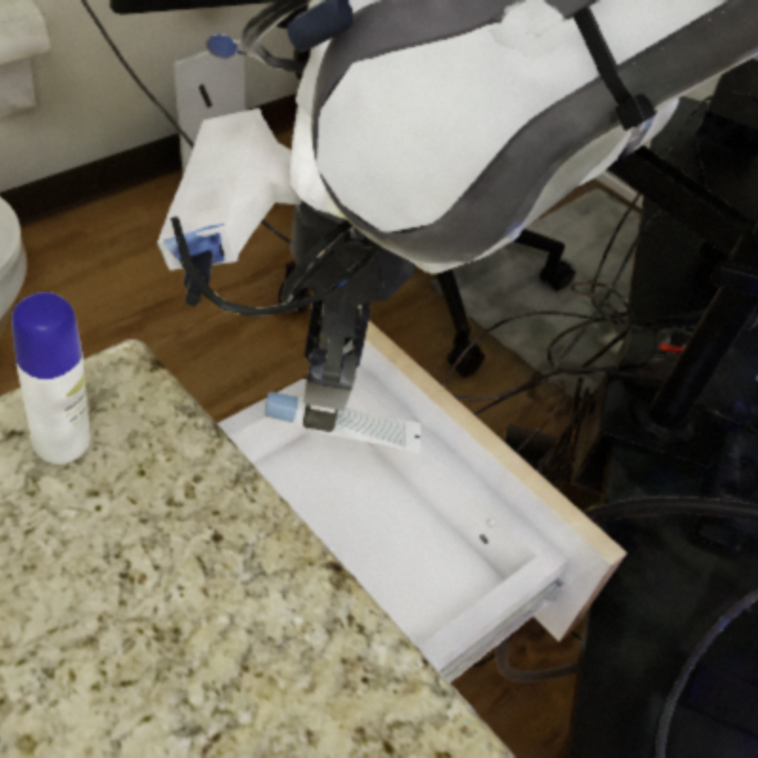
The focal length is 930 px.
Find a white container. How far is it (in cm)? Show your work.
Pixel: (50, 404)
Opposite edges: (26, 417), (86, 408)
Size in pixels = sqrt((86 - 26)^2 + (417 - 408)^2) = 61 px
Physical size ≈ 3.6 cm
Distance from the camera = focal length * physical size / size in pixels = 930 * 3.6 / 61 = 54.9 cm
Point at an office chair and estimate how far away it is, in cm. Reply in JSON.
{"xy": [554, 266], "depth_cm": 202.7}
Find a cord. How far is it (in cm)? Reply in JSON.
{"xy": [686, 671], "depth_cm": 62.8}
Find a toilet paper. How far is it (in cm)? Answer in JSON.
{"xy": [16, 90], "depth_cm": 178.0}
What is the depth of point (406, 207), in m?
0.332
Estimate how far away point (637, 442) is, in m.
0.810
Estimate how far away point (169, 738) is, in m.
0.488
